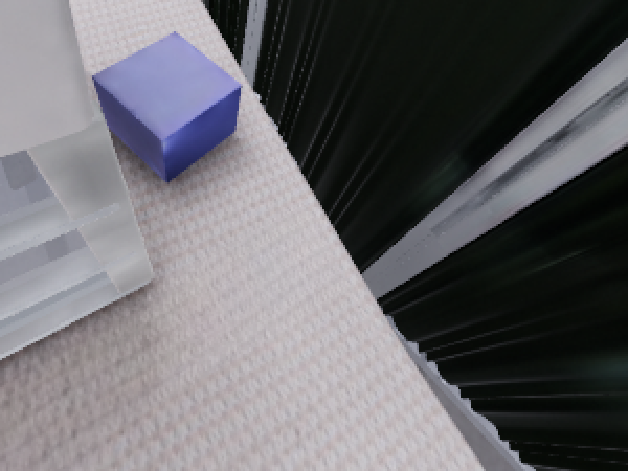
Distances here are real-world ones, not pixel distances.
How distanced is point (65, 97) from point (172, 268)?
0.676 ft

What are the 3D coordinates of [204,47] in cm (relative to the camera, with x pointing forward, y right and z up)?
(35.7, -11.3, 18.8)

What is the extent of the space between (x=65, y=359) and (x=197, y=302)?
0.080 m

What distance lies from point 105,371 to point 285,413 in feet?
0.363

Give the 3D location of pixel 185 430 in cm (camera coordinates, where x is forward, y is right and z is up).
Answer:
(26.9, -7.9, -10.1)

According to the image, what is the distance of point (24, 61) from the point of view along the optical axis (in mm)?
79

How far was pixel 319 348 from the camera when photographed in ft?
0.993

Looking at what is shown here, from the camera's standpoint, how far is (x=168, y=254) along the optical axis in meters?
0.294

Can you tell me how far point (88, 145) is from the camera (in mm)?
120

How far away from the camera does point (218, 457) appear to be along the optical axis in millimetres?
270

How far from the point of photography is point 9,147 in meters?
0.102

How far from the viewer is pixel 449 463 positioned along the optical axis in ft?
0.996

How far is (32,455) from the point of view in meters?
0.247
